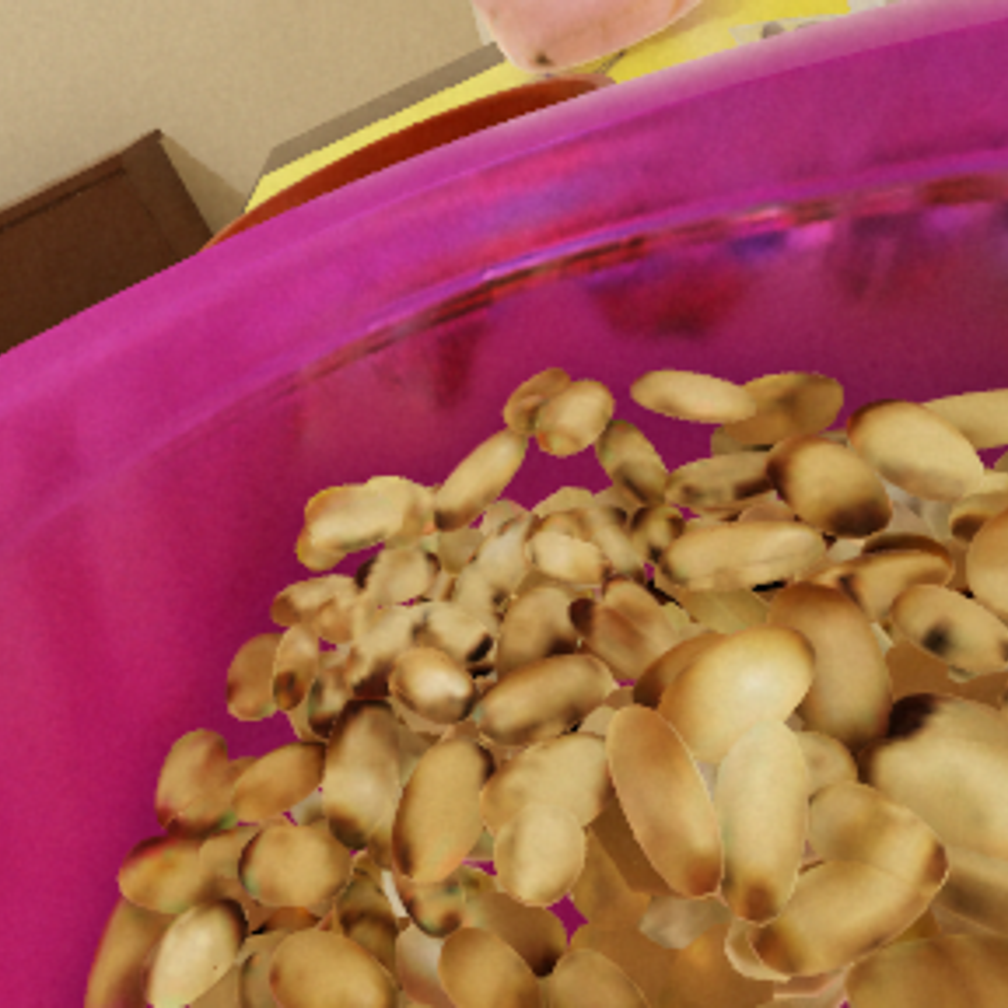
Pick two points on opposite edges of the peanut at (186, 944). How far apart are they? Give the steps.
Real size ≈ 1.0 cm
Endpoints: (168, 926), (220, 977)
Apparent size = √((220 − 168)² + (977 − 926)²) = 73 px
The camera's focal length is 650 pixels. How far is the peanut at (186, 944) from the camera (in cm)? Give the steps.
Distance = focal length × real size ÷ apparent size = 650 × 1.0 ÷ 73 = 8.9 cm
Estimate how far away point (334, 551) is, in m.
0.10
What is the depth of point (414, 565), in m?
0.11
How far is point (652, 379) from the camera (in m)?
0.10
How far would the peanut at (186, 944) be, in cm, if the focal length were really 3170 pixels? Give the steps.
Distance = focal length × real size ÷ apparent size = 3170 × 1.0 ÷ 73 = 43.4 cm
